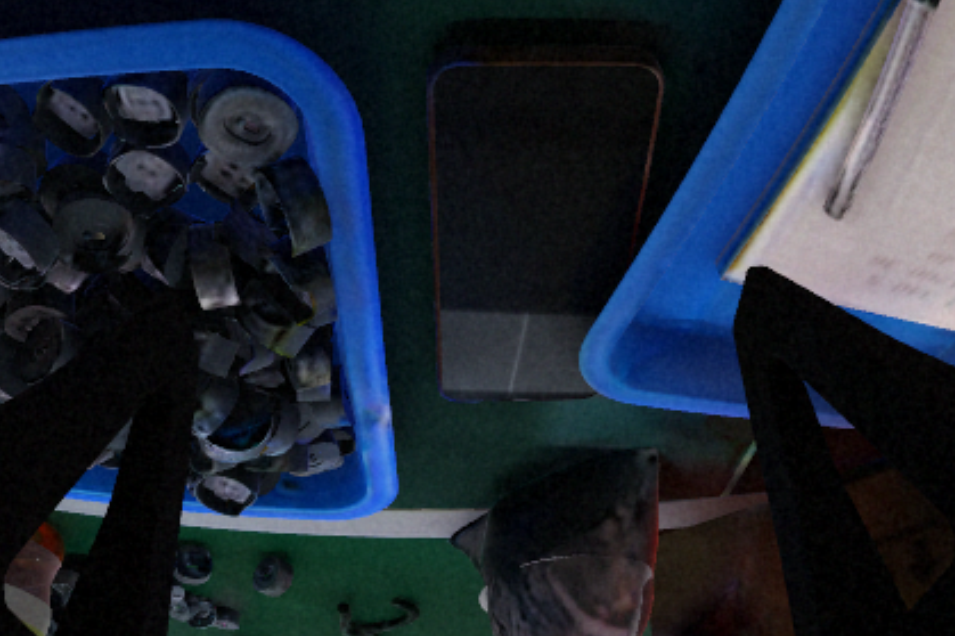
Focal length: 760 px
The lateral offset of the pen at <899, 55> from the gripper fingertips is 132 millimeters to the right.
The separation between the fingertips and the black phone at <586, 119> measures 118 millimeters.
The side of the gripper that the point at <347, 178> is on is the left.
